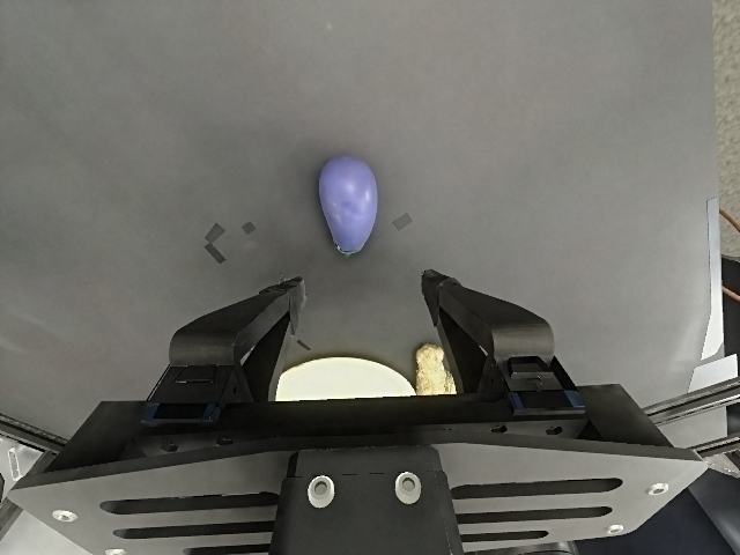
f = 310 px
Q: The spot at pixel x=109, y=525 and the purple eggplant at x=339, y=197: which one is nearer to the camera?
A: the spot at pixel x=109, y=525
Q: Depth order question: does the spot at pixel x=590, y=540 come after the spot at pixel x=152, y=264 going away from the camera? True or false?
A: true
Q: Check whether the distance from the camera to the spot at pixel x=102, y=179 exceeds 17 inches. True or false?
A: false
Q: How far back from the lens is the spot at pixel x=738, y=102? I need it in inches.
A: 34.4 inches
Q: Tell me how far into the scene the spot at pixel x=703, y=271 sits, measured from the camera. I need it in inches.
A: 11.3 inches
